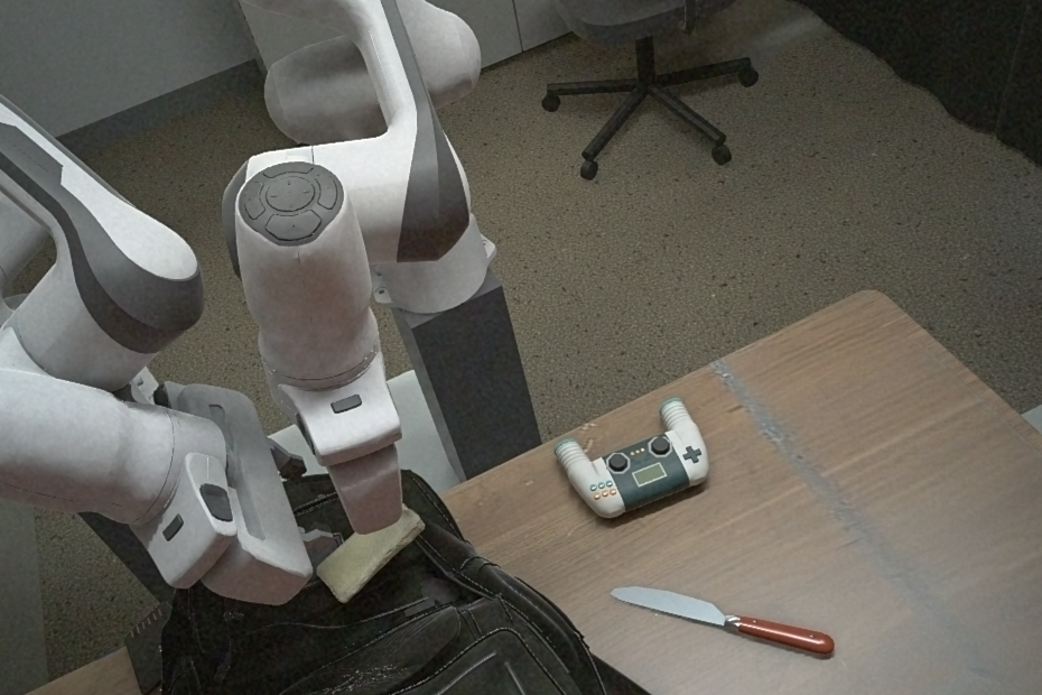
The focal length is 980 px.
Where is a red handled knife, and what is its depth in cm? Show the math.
Pixel: (664, 599)
Edges: (616, 588), (834, 647)
Size in pixels = √((834 − 616)² + (647 − 588)²) = 226 px
Actual size ≈ 21.4 cm
Depth = focal length × actual size / size in pixels = 980 × 21.4 / 226 = 92.8 cm
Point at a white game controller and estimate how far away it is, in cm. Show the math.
Pixel: (647, 462)
Edges: (572, 485), (701, 435)
Size in pixels = √((701 − 572)² + (485 − 435)²) = 138 px
Actual size ≈ 15.2 cm
Depth = focal length × actual size / size in pixels = 980 × 15.2 / 138 = 107.9 cm
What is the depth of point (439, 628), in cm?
87.1
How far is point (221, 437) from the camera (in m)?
0.739
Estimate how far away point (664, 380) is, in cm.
226.4
